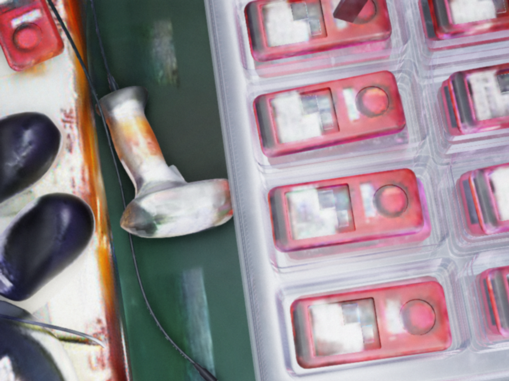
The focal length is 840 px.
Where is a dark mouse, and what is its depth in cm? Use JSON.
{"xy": [40, 256], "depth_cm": 67.3}
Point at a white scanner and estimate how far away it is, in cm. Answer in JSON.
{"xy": [165, 189], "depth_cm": 68.5}
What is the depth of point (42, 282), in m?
0.690
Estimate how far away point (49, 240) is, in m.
0.673
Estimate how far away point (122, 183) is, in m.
0.734
